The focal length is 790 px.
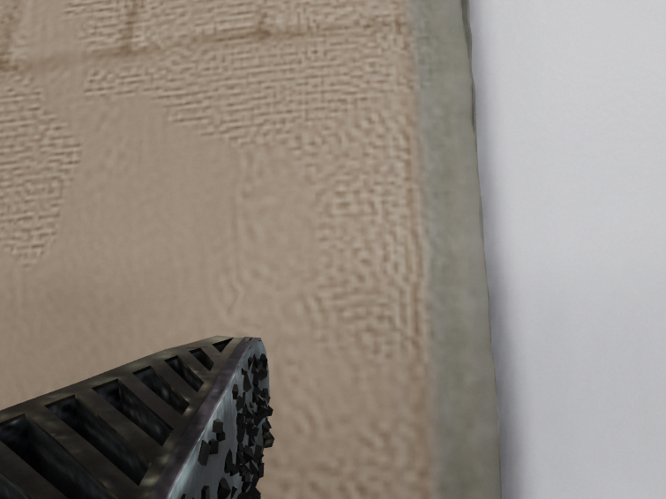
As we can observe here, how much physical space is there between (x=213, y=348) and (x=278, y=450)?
0.234 ft

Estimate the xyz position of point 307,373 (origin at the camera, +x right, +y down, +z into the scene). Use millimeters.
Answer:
(-4, 21, 135)

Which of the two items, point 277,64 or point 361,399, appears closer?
point 361,399

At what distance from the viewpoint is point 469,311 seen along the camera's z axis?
137mm

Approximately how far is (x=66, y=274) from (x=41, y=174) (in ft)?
0.08

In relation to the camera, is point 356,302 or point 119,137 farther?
point 119,137

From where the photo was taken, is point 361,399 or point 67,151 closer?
point 361,399

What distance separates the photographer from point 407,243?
0.14m

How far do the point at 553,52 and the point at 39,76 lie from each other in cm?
11.0

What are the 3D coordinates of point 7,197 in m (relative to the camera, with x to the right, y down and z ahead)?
(-0.067, -0.011, 0.160)

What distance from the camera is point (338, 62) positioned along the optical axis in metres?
0.16

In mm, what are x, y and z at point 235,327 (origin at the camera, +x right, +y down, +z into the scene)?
(-18, 14, 141)

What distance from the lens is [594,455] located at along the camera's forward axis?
0.435 feet

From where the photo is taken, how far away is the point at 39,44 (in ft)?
0.57

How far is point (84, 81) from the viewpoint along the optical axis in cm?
16.8

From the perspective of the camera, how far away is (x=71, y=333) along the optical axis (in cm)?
14.7

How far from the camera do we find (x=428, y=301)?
5.45 inches

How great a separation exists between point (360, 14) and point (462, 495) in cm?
9.7

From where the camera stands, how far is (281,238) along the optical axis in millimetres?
147

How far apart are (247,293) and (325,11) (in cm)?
6.3
